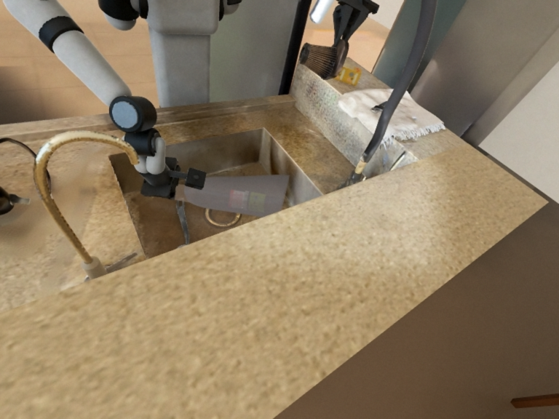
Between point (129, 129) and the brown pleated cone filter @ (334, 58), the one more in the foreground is point (129, 129).
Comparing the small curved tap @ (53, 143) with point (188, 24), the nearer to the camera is the small curved tap @ (53, 143).
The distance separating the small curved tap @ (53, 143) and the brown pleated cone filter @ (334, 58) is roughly 580 millimetres.
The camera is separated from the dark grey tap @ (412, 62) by 463 millimetres.
